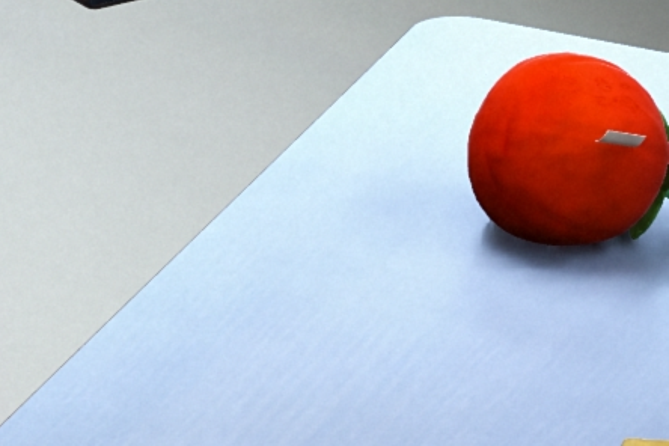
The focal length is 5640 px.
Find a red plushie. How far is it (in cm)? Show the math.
Position in the image: (534, 149)
Edge pixels: (568, 51), (568, 245)
Apparent size = 245 - 51 = 194 px
Real size: about 5.1 cm
Distance from the camera = focal length * real size / apparent size = 5640 * 5.1 / 194 = 148.3 cm
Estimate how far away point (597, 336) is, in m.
1.427
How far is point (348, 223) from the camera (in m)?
1.490
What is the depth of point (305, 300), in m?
1.442
